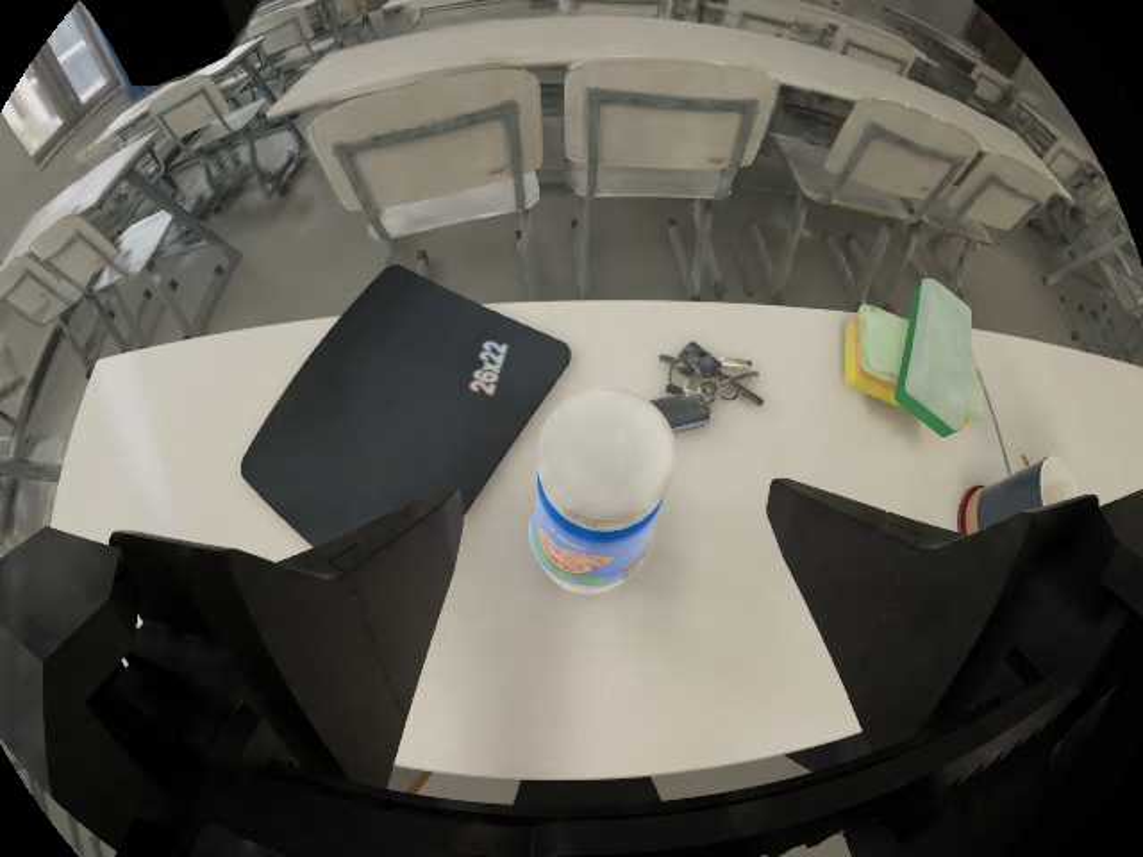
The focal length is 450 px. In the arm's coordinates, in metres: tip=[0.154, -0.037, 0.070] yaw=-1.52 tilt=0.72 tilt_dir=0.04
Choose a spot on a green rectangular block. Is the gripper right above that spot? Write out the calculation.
Green rectangular block: at (931, 359)
Where the gripper would land: (616, 512)
Error right in the picture ≈ 0.293 m
Error up in the picture ≈ 0.135 m
Picture right, in the arm's axes = (cos(yaw), sin(yaw)) = (cos(-1.52), sin(-1.52)) = (0.051, -0.999)
Picture up, in the arm's axes = (-sin(yaw), cos(yaw)) = (0.999, 0.051)
Move = error right × picture right + error up × picture up = 0.293 × (0.051, -0.999) + 0.135 × (0.999, 0.051) = (0.150, -0.286) m
New position = tip + move = (0.154, -0.037) + (0.150, -0.286) = (0.304, -0.323) m
Length of the move = √(0.150² + (-0.286)²) = 0.323 m
Lined up (within 0.02 m)? 0.323 ≥ 0.02, so no
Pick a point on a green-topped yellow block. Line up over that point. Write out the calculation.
Green-topped yellow block: at (863, 372)
Where the gripper would land: (616, 512)
Error right in the picture ≈ 0.254 m
Error up in the picture ≈ 0.150 m
Picture right, in the arm's axes = (cos(yaw), sin(yaw)) = (cos(-1.52), sin(-1.52)) = (0.051, -0.999)
Picture up, in the arm's axes = (-sin(yaw), cos(yaw)) = (0.999, 0.051)
Move = error right × picture right + error up × picture up = 0.254 × (0.051, -0.999) + 0.150 × (0.999, 0.051) = (0.163, -0.246) m
New position = tip + move = (0.154, -0.037) + (0.163, -0.246) = (0.317, -0.283) m
Length of the move = √(0.163² + (-0.246)²) = 0.295 m
Already lined up (within 0.02 m)? 0.295 ≥ 0.02, so no
